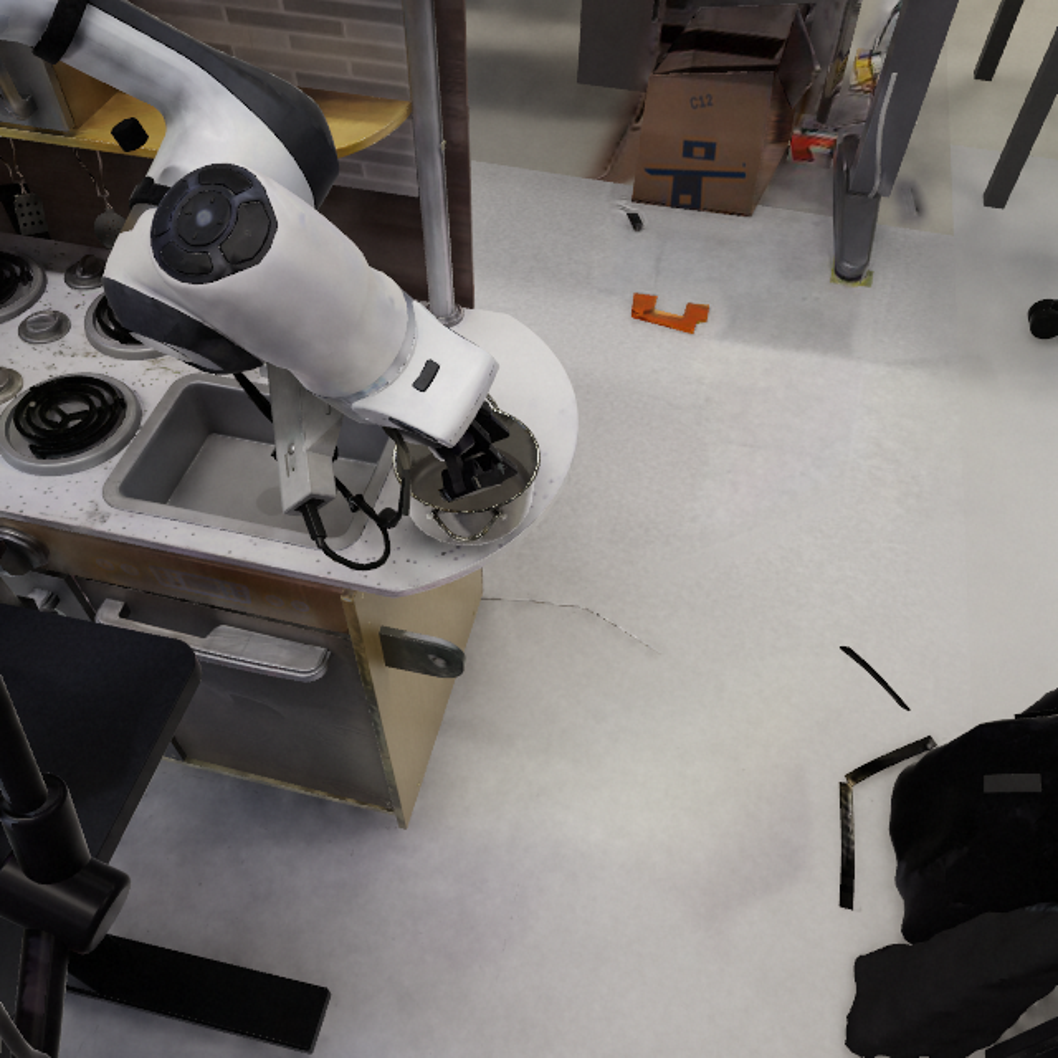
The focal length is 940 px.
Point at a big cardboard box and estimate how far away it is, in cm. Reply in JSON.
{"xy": [690, 109], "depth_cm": 197.9}
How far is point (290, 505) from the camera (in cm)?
63.9
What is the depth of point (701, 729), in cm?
136.1
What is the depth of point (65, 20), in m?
0.491
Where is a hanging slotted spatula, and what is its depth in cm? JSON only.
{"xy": [17, 200], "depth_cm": 99.9}
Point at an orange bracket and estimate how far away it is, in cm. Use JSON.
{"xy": [660, 318], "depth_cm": 191.0}
